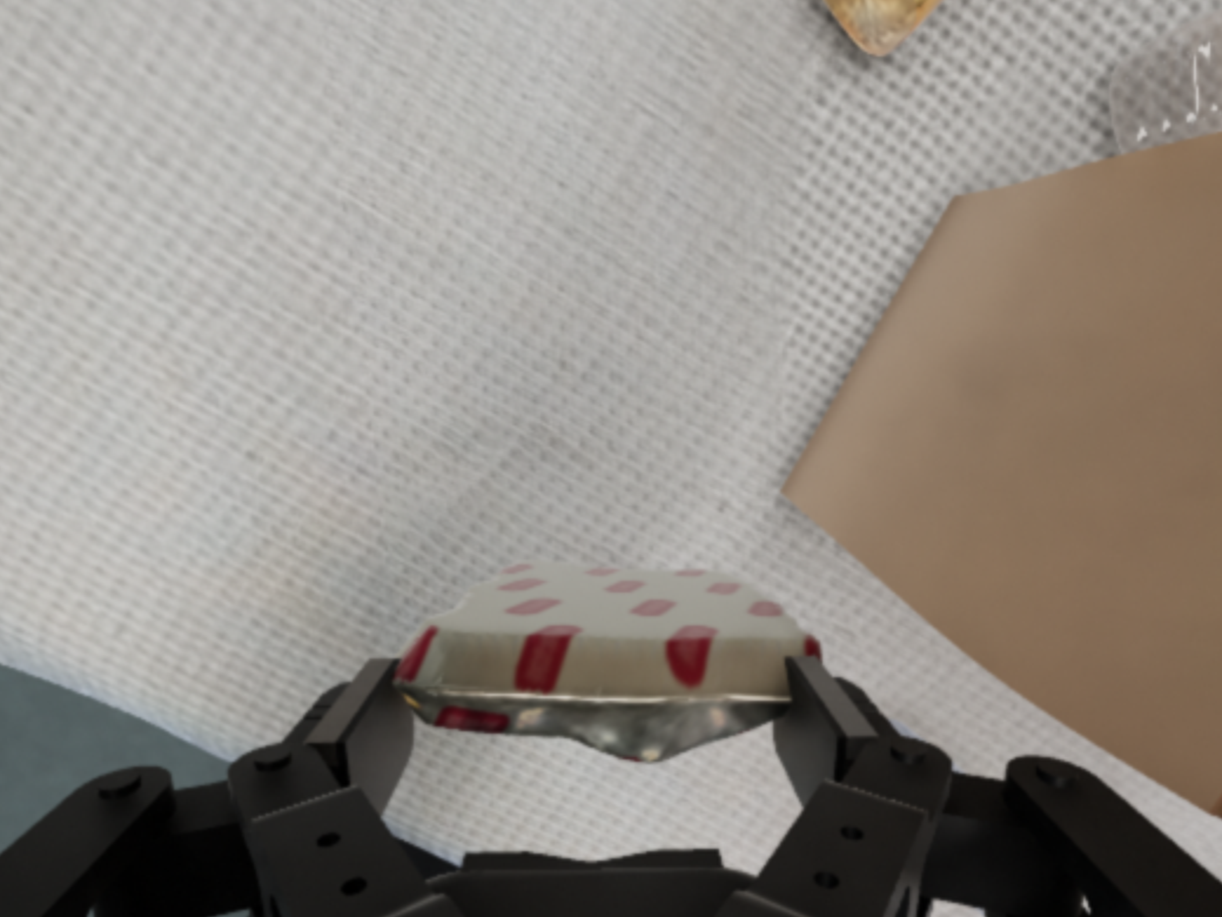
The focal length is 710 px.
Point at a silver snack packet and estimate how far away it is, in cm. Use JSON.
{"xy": [628, 628], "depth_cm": 14.9}
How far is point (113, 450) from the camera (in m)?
0.372
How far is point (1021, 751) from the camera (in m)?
0.430
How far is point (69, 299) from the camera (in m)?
0.352
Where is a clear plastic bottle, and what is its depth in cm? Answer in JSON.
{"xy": [1185, 76], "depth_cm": 29.4}
